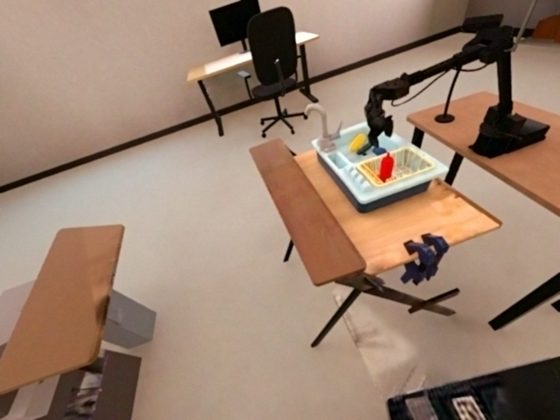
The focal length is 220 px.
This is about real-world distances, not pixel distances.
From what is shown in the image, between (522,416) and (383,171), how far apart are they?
21.05 inches

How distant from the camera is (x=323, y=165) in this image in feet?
2.804

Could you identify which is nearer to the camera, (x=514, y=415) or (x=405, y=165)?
(x=514, y=415)

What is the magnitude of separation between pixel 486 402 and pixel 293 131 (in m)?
2.497

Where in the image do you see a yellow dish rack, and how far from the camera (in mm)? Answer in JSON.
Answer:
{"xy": [363, 171], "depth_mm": 666}

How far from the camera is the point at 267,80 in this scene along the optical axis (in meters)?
2.185

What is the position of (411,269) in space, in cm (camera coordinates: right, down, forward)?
(35.7, 16.0, 58.8)

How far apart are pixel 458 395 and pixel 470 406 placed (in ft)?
0.059

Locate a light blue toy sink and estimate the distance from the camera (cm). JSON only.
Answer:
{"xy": [345, 171], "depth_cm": 69.3}

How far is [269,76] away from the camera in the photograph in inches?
85.32

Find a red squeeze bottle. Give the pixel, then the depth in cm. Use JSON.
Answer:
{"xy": [389, 163], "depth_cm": 59.3}

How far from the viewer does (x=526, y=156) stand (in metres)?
0.695

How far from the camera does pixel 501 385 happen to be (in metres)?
0.396

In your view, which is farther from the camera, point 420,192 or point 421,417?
point 420,192

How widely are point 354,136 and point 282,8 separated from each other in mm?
1715

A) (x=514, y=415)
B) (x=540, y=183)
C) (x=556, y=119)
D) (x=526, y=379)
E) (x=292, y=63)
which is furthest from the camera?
(x=292, y=63)

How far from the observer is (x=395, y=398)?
41.6 centimetres

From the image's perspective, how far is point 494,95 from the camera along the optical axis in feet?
3.162

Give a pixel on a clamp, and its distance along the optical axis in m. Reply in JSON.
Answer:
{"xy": [414, 273], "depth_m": 0.586}

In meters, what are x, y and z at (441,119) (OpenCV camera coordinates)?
(0.683, -0.383, 0.918)

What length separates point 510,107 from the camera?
2.086ft
